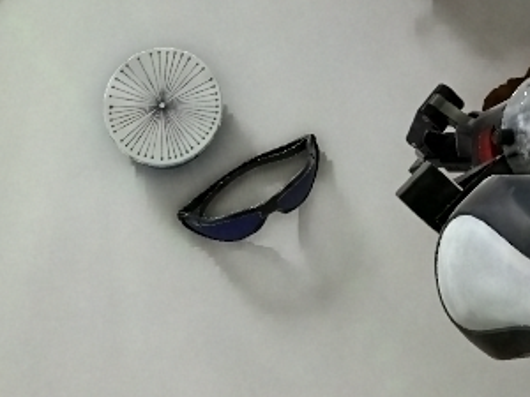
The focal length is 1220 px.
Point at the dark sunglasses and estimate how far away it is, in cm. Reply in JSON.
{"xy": [241, 223], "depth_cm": 104.3}
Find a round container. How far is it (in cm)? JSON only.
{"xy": [179, 103], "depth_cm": 105.5}
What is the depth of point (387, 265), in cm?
105.4
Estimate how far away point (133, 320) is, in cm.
108.0
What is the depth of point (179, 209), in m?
1.082
